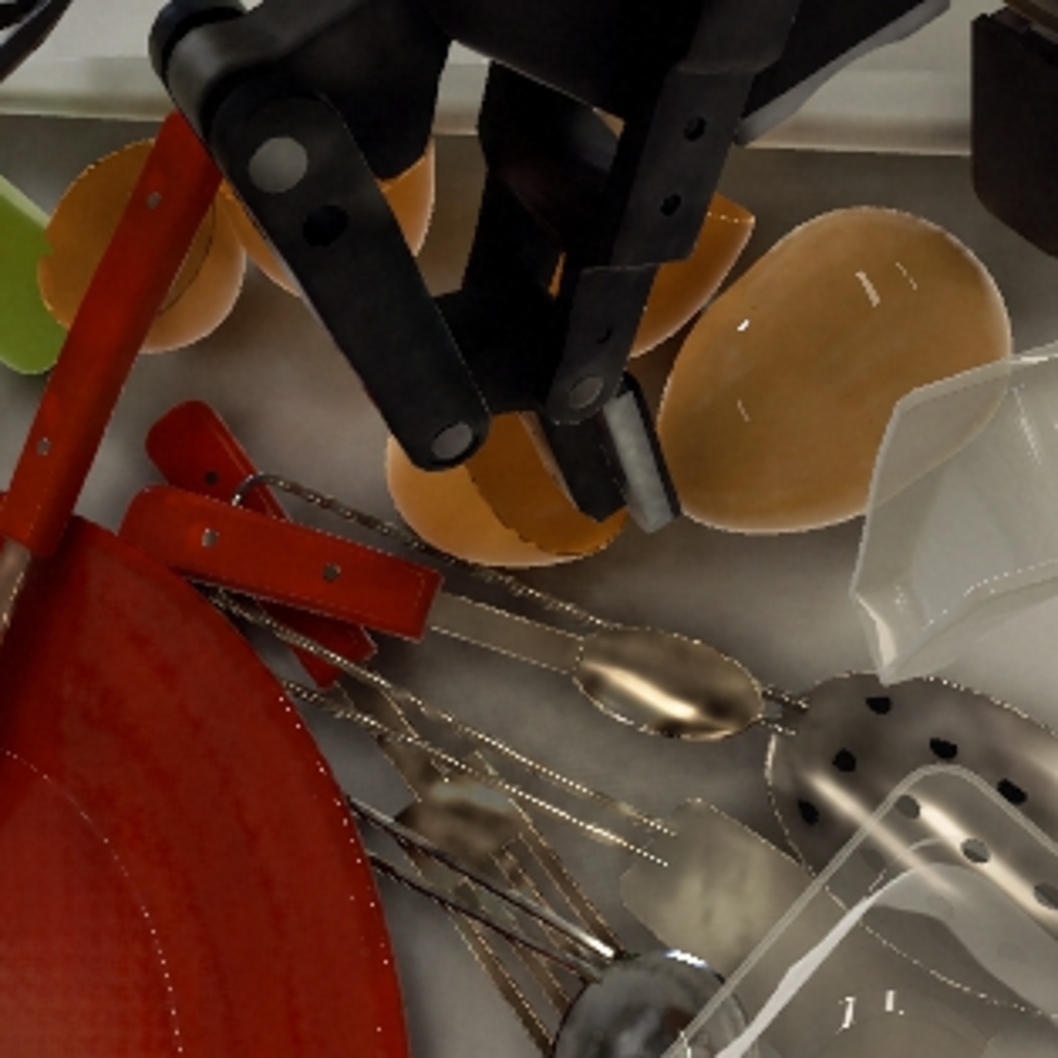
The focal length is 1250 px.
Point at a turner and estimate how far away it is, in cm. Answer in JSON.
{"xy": [712, 860], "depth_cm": 20.9}
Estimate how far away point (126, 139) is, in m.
0.313
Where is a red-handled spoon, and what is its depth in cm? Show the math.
Position in the image: (294, 557)
Endpoints: (128, 506), (760, 715)
Span in pixels = √((760 - 128)² + (715 - 506)²) = 666 px
Real span ≈ 12.6 cm
Depth = focal length · real span / span in pixels = 1250 · 12.6 / 666 = 23.6 cm
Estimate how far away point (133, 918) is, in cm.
23.6
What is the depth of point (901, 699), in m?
0.208
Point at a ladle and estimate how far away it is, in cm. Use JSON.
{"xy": [587, 1036], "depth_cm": 20.5}
